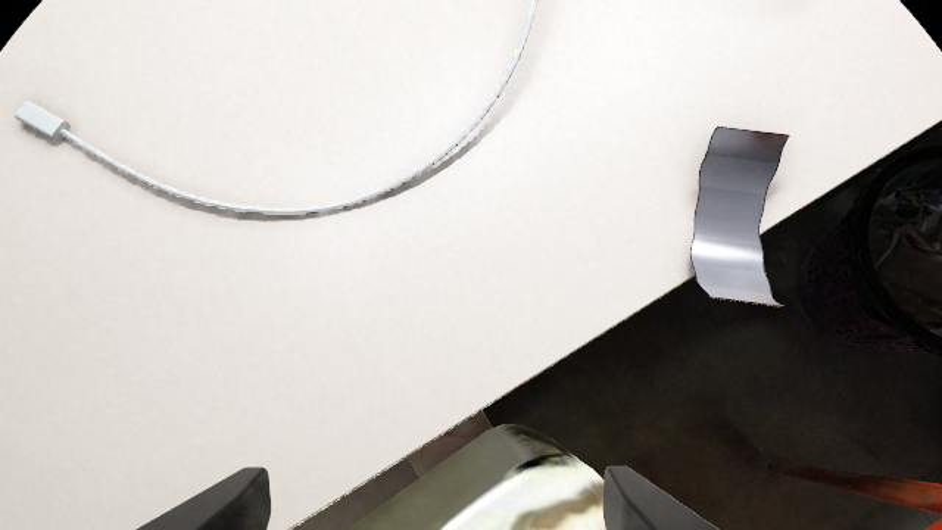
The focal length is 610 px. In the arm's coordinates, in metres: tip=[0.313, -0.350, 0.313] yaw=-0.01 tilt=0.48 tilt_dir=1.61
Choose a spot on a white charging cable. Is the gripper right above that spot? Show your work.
White charging cable: at (34, 112)
Going straight down, the gripper lands at: (473, 437)
Gap right in the image ≈ -0.198 m
Gap up in the image ≈ 0.152 m
Image right, in the arm's axes = (cos(yaw), sin(yaw)) = (cos(-0.01), sin(-0.01)) = (1.000, -0.010)
Image up, in the arm's axes = (-sin(yaw), cos(yaw)) = (0.010, 1.000)
Move = gap right * image right + gap up * image up = -0.198 * (1.000, -0.010) + 0.152 * (0.010, 1.000) = (-0.196, 0.154) m
New position = tip + move = (0.313, -0.350) + (-0.196, 0.154) = (0.117, -0.196) m
Distance to move = sqrt((-0.196)^2 + 0.154^2) = 0.249 m
Lined up (within 0.02 m)? 0.249 >= 0.02, so no
